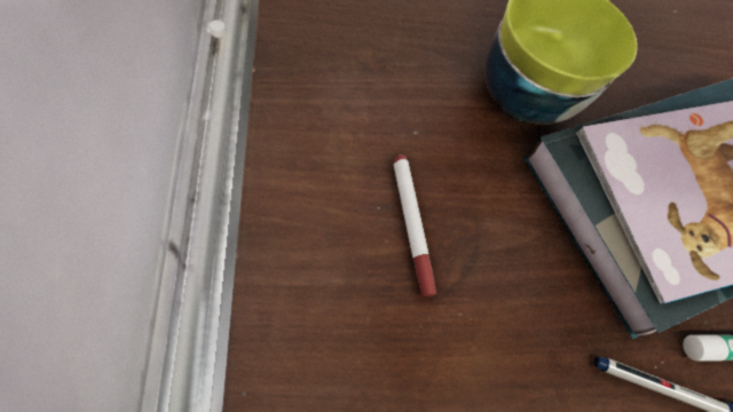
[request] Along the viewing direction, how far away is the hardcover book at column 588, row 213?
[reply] 351 mm
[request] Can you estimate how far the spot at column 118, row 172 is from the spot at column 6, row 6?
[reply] 127 mm
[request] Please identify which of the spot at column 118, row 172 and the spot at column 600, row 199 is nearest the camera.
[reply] the spot at column 118, row 172
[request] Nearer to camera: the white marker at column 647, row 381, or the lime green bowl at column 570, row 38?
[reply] the white marker
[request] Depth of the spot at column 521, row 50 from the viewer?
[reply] 350 mm
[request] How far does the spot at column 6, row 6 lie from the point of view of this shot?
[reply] 180 mm
